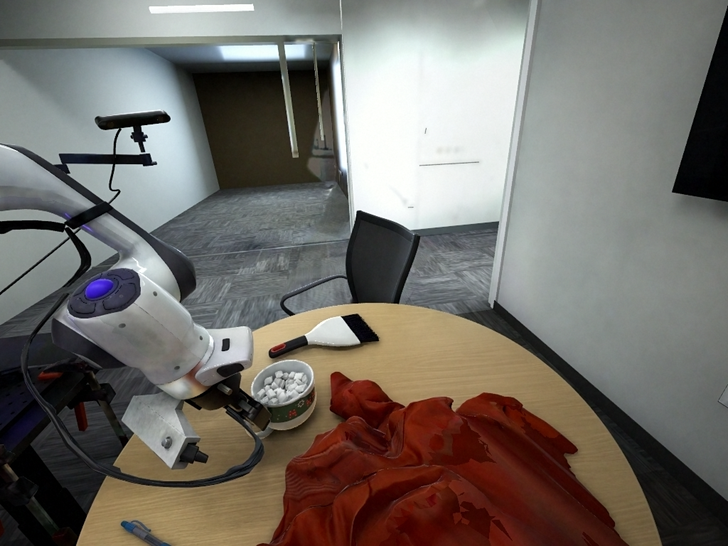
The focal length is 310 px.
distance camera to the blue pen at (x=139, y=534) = 0.442 m.
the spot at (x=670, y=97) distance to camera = 1.015 m.
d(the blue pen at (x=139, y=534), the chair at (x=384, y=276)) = 0.925 m.
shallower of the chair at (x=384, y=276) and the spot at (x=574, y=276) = The chair at (x=384, y=276).
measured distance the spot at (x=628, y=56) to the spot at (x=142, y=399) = 1.758 m.
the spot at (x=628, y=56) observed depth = 1.131 m.
